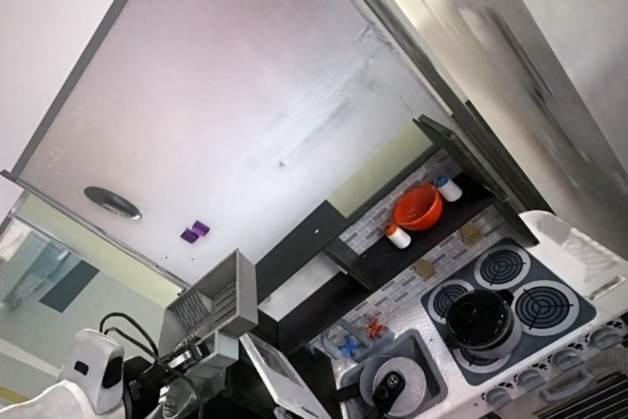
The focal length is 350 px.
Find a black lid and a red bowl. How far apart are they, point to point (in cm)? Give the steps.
Black lid: at (469, 323), depth ≈ 68.3 cm
Red bowl: at (416, 208), depth ≈ 78.0 cm
Offset in the image plane ≈ 23.2 cm
Depth offset = 78.0 - 68.3 = 9.7 cm
Distance = √(offset in the image plane² + depth offset²) = √(23.2² + 9.7²) = 25.1 cm
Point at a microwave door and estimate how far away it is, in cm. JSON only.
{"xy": [286, 383], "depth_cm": 63.8}
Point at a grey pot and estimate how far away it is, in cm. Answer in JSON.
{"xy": [509, 343], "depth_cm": 65.4}
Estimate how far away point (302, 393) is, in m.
0.648
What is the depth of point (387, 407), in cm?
75.5
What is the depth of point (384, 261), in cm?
77.8
